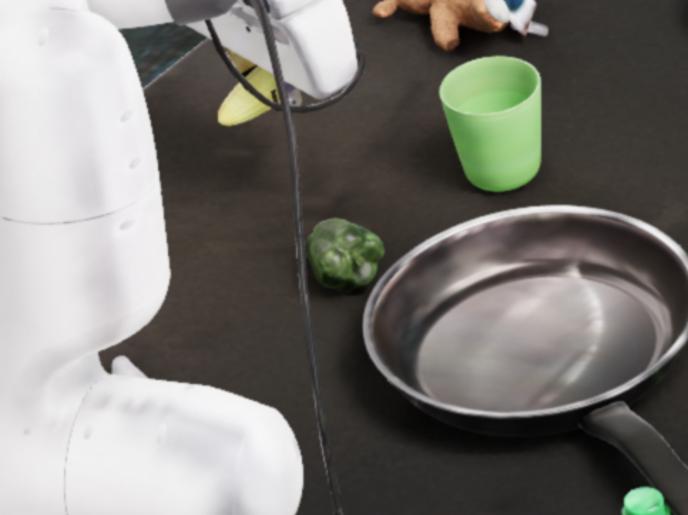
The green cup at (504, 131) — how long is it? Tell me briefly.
Around 0.10 m long.
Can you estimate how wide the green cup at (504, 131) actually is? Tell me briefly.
0.07 m, roughly.
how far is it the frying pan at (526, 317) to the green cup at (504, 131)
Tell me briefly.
Approximately 0.16 m.
